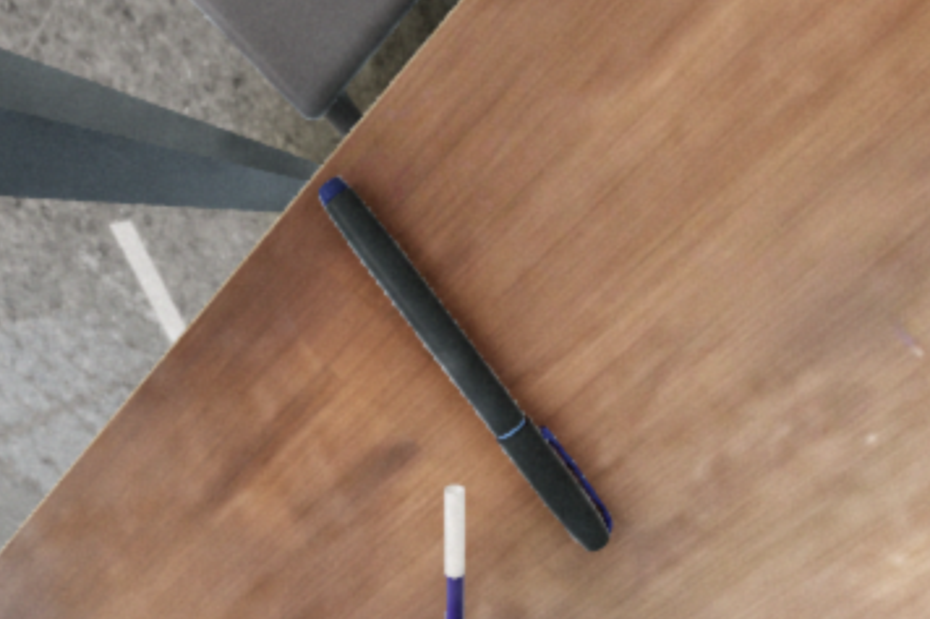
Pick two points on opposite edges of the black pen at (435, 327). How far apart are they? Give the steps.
Physical size ≈ 9.4 cm
Edge pixels: (326, 182), (512, 430)
Size in the image = √((512 - 326)² + (430 - 182)²) = 310 px
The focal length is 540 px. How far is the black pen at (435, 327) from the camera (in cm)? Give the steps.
Distance = focal length × physical size / size in the image = 540 × 9.4 / 310 = 16.4 cm
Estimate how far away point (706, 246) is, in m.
0.17
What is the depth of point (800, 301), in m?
0.17
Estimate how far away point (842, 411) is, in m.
0.18
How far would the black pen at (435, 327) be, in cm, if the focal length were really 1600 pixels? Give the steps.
Distance = focal length × physical size / size in the image = 1600 × 9.4 / 310 = 48.5 cm
